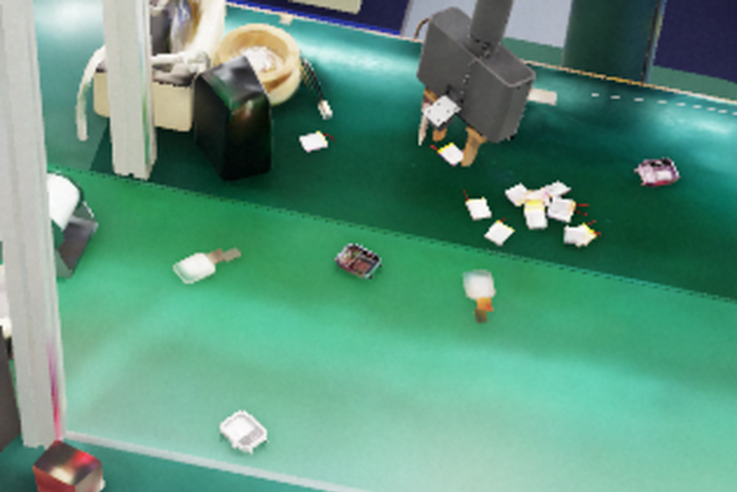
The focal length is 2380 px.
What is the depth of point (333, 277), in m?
2.712
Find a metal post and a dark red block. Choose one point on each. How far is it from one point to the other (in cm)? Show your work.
Metal post: at (132, 108), depth ≈ 267.2 cm
Dark red block: at (54, 467), depth ≈ 243.8 cm
Offset across the image ≈ 39.0 cm
Depth offset = 267.2 - 243.8 = 23.4 cm
Distance = √(offset across the image² + depth offset²) = √(39.0² + 23.4²) = 45.5 cm
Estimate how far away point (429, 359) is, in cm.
265.5
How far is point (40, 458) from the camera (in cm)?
244.4
